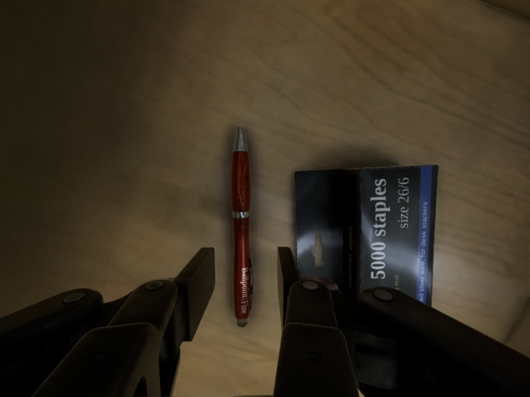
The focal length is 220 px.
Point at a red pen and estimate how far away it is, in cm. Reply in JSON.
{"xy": [239, 205], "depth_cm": 13.9}
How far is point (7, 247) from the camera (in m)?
0.163
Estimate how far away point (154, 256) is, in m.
0.159
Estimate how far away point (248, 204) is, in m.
0.141
